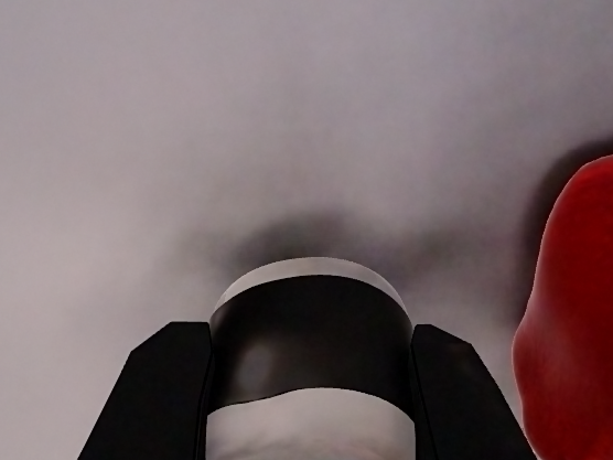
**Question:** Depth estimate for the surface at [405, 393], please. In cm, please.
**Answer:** 10.2

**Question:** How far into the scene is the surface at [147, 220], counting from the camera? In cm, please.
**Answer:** 12.9

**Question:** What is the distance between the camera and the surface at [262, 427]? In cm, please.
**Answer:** 9.5

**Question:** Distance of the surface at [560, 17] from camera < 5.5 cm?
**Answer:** no

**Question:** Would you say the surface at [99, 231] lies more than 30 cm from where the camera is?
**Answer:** no

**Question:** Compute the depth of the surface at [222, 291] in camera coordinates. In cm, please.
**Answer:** 14.1

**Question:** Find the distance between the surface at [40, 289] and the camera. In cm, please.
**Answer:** 14.0

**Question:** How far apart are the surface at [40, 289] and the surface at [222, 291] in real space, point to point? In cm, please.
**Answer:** 3.6

